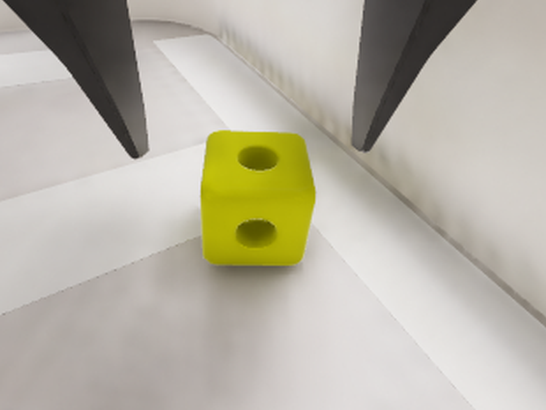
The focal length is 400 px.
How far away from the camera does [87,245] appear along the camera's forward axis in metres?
0.130

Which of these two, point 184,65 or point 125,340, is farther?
point 184,65

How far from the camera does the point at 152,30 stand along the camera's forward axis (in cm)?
27.5

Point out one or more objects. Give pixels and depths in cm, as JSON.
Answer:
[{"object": "yellow block", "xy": [245, 175], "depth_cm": 11.2}]

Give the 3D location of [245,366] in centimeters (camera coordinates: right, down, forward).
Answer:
(-0.8, 4.2, 10.6)

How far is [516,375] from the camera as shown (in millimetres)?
112

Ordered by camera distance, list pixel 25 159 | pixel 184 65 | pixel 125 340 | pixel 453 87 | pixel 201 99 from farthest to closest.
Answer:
pixel 184 65 > pixel 201 99 > pixel 25 159 > pixel 453 87 > pixel 125 340

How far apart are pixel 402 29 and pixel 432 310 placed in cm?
8.3

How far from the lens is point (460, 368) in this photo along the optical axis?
0.112m

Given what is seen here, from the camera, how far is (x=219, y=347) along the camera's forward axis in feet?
0.359

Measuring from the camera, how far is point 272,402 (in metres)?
0.101

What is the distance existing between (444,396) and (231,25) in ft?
0.773

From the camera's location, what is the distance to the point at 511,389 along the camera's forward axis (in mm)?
109

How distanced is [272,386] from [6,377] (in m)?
0.066

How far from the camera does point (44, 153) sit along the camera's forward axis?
0.164 meters

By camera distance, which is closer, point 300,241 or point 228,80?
point 300,241

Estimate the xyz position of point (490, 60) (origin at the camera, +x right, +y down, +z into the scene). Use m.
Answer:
(0.067, -0.045, 0.124)

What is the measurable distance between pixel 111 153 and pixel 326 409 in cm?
12.9
